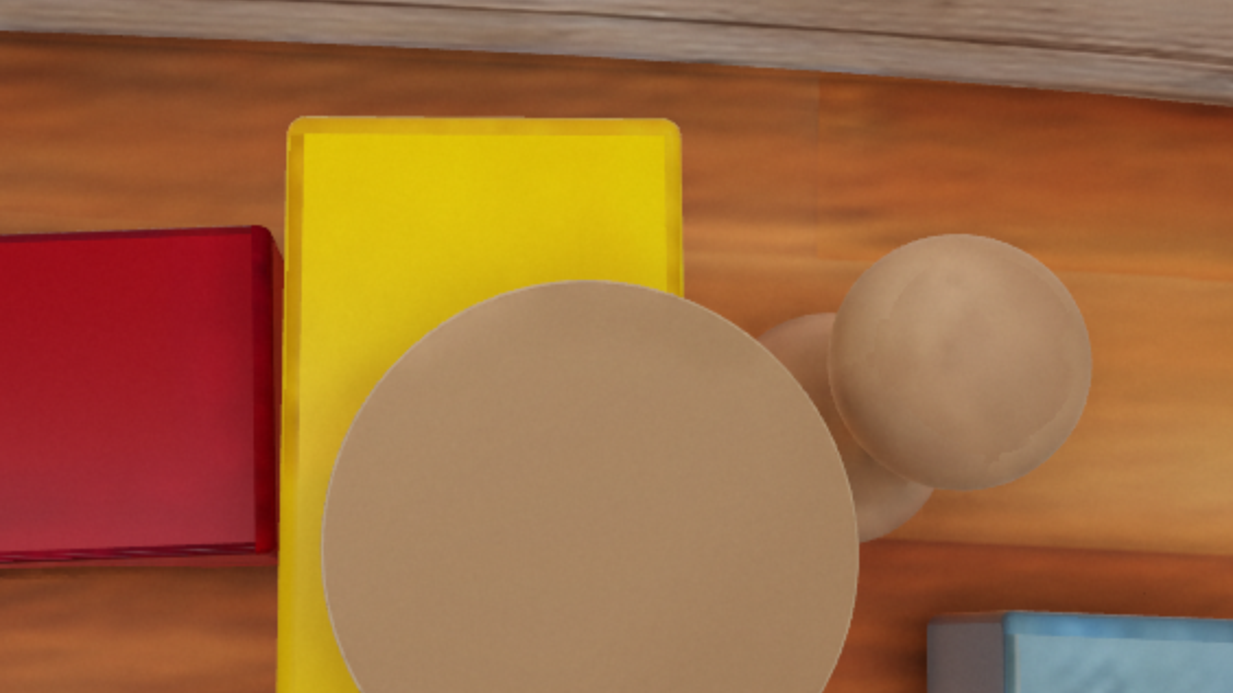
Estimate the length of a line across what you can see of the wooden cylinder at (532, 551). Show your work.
Real size ≈ 2.8 cm
Endpoints: (321, 551), (858, 551)
Size in the image = 858 - 321 = 537 px
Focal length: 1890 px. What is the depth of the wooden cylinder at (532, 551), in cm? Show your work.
Depth = focal length · real size / size in the image = 1890 · 2.8 / 537 = 9.9 cm
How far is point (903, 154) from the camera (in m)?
0.20
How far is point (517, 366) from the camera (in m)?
0.10
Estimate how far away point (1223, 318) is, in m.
0.20
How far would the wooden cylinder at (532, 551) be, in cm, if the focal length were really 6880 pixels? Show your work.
Depth = focal length · real size / size in the image = 6880 · 2.8 / 537 = 35.9 cm
